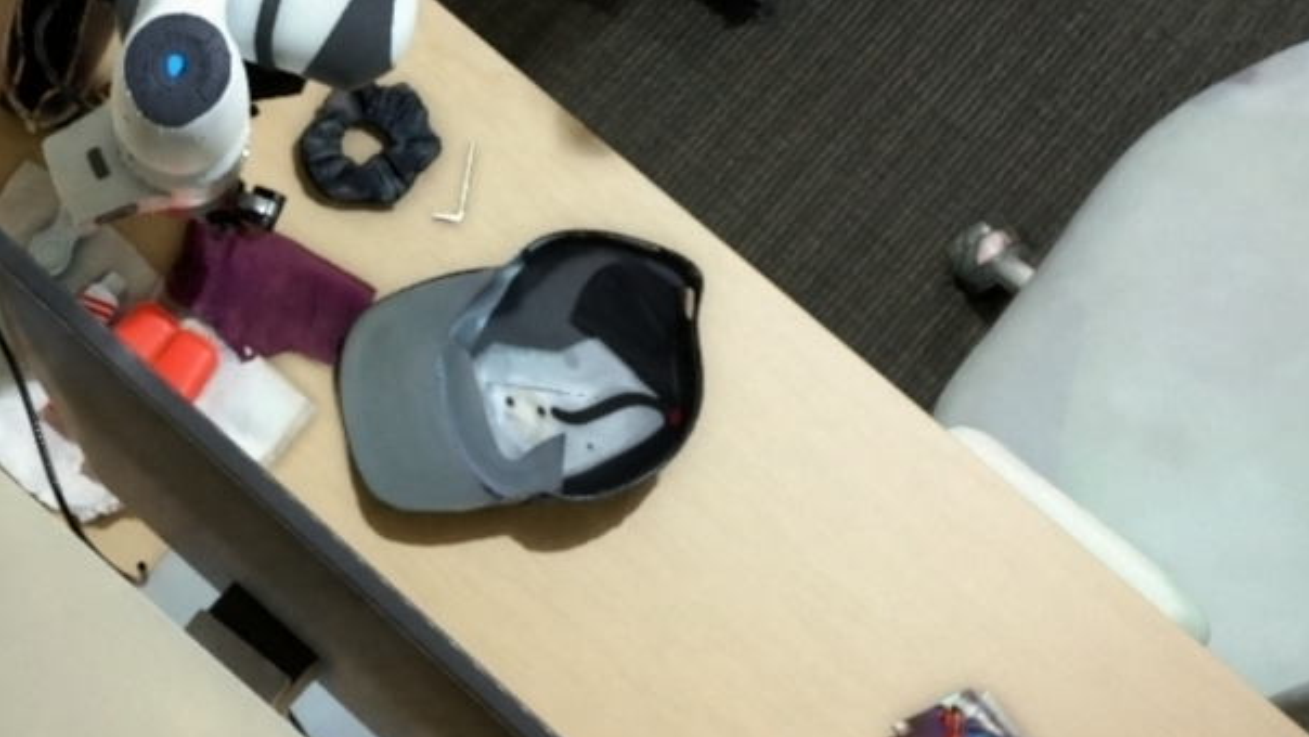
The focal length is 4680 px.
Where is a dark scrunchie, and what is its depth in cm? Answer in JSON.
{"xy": [421, 150], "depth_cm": 327.4}
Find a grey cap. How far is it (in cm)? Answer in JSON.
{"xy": [586, 408], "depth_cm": 324.8}
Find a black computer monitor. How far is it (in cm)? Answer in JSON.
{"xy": [406, 703], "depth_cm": 274.7}
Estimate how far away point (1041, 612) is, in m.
3.218
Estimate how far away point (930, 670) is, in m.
3.206
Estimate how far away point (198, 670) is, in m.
2.435
